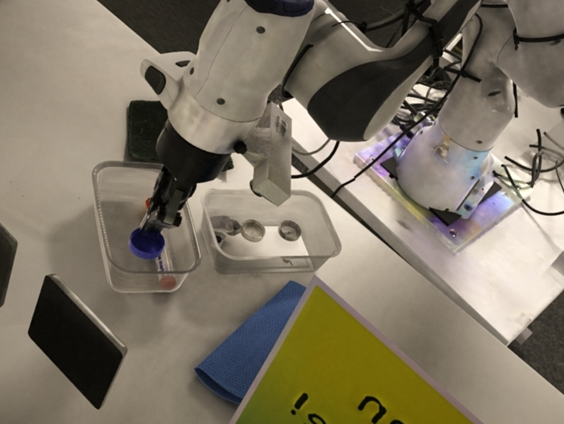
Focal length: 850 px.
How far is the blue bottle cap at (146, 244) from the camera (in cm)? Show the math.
Actual span ≈ 3.8 cm
Opposite edges: (129, 239), (163, 249)
Span in pixels = √((163 − 129)² + (249 − 239)²) = 35 px
Distance from the camera = focal length × actual span / span in pixels = 850 × 3.8 / 35 = 92.3 cm
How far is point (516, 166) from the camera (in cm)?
176.5
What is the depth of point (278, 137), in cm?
92.0
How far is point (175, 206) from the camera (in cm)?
89.2
